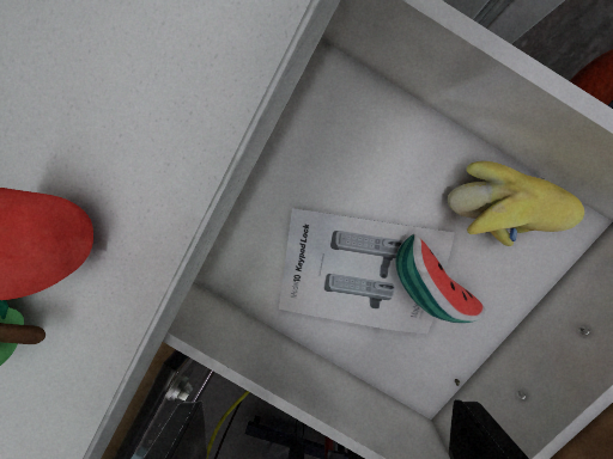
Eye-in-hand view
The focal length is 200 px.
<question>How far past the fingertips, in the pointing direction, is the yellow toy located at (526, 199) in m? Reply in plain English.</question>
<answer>Looks like 0.139 m.</answer>
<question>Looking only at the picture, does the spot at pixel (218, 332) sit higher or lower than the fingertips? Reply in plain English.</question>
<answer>In the picture, the spot at pixel (218, 332) appears higher than the fingertips.</answer>
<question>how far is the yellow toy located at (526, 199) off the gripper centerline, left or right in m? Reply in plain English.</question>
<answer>Looks like 0.212 m right.</answer>
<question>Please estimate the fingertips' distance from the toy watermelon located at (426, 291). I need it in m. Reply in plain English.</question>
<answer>0.205 m, roughly.</answer>
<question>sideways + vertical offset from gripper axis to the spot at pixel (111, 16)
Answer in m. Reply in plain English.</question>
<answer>To center the spot at pixel (111, 16) on the tool axis, the gripper moves 0.110 m left and 0.169 m up.</answer>
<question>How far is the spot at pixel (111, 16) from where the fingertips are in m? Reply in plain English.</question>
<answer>Roughly 0.209 m.</answer>
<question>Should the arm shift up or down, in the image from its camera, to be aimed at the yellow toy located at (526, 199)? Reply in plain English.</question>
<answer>I'd say up.</answer>
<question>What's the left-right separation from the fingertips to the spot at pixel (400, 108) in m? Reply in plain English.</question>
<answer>That's 0.108 m right.</answer>
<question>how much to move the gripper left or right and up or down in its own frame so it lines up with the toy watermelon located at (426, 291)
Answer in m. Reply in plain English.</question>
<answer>The alignment correction needed for the toy watermelon located at (426, 291) in the tool frame is 0.130 m right and 0.029 m down.</answer>
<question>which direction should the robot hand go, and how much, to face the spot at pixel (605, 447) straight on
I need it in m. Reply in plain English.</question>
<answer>0.267 m right and 0.153 m down in the gripper's frame.</answer>
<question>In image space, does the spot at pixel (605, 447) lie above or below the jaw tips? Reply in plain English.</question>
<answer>In the photo, the spot at pixel (605, 447) is below the jaw tips.</answer>
